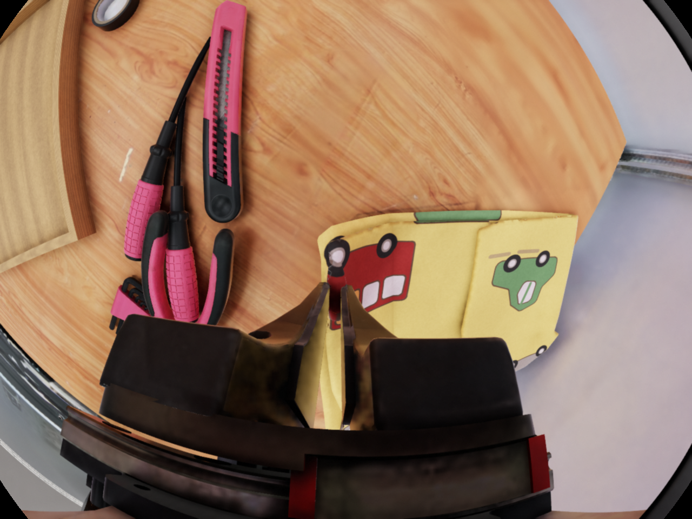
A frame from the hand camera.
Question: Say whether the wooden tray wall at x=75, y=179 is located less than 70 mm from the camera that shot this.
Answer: no

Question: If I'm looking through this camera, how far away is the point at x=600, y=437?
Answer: ~15.5 cm

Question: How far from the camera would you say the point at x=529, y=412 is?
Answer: ~24.3 cm

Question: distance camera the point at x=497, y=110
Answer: ~18.8 cm

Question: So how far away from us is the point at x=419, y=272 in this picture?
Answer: ~21.0 cm

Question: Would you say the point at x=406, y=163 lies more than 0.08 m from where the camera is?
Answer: yes

